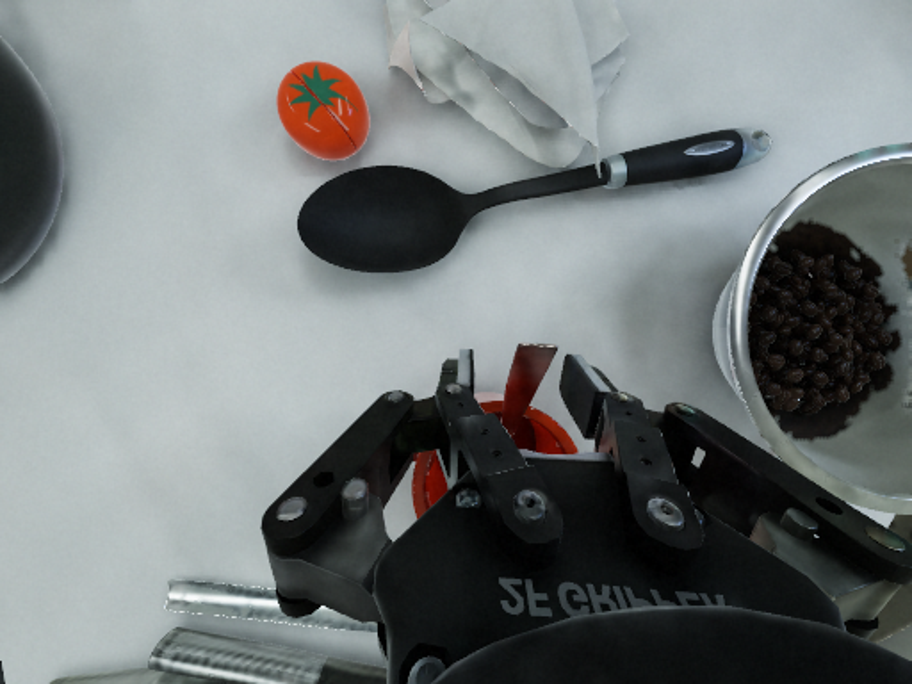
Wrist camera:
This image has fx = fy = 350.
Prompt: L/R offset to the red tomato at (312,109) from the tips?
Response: 12.3 cm left, roughly.

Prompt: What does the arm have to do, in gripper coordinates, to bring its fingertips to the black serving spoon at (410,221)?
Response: It's 6.6 cm left, 6.0 cm up and 12.5 cm forward in the gripper's frame.

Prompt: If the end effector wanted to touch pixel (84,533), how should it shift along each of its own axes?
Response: Measured from the fingertips in the tool frame, pixel (84,533) lies 31.5 cm left, 16.2 cm down and 3.5 cm forward.

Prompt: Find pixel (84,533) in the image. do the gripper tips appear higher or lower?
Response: In the image, the gripper tips appear higher than pixel (84,533).

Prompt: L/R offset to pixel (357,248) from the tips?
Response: 10.1 cm left, roughly.

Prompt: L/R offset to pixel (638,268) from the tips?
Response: 10.7 cm right, roughly.

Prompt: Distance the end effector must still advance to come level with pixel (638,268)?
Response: About 11.7 cm.

